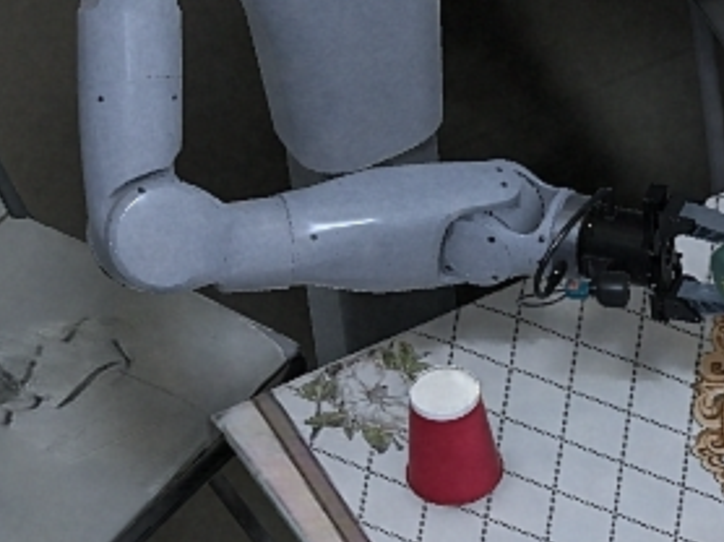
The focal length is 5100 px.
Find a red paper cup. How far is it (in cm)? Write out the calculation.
Position in the image: (446, 413)
Opposite edges: (454, 365), (454, 505)
Size in the image = 505 - 365 = 140 px
Physical size ≈ 12.8 cm
Distance from the camera = focal length * physical size / size in the image = 5100 * 12.8 / 140 = 466.3 cm
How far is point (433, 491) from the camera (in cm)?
460.0
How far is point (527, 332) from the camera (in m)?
4.752
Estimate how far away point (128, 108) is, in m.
4.448
